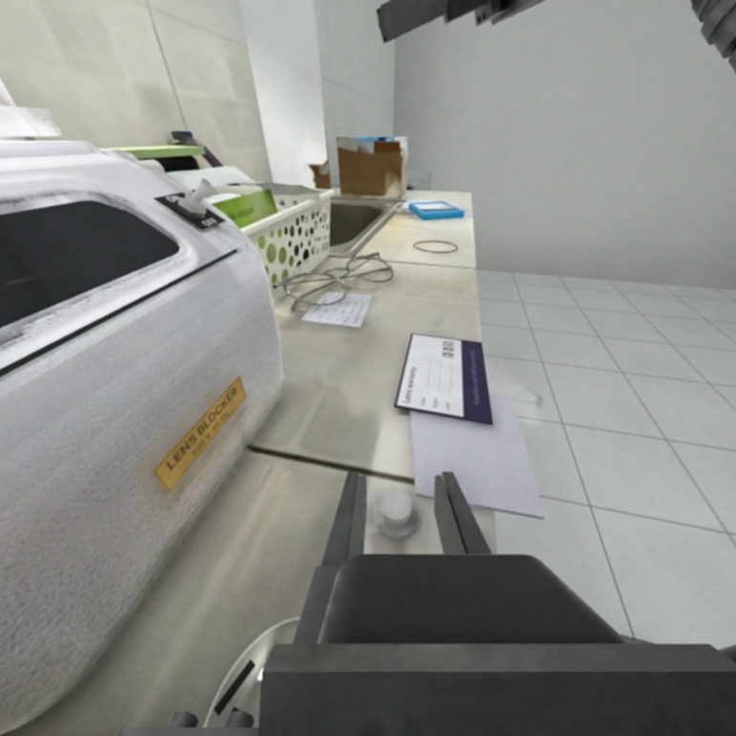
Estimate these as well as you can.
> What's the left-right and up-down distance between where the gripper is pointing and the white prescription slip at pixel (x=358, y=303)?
1.2 inches left, 2.3 inches up
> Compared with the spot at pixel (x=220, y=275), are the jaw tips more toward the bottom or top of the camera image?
bottom
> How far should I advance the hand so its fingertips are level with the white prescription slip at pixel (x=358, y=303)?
about 7.9 inches
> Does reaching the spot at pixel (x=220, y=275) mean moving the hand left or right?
left
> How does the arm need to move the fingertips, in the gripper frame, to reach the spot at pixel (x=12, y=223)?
7.2 inches left, 4.1 inches up, 2.3 inches forward
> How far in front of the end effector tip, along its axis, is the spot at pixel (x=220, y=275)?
about 1.0 inches
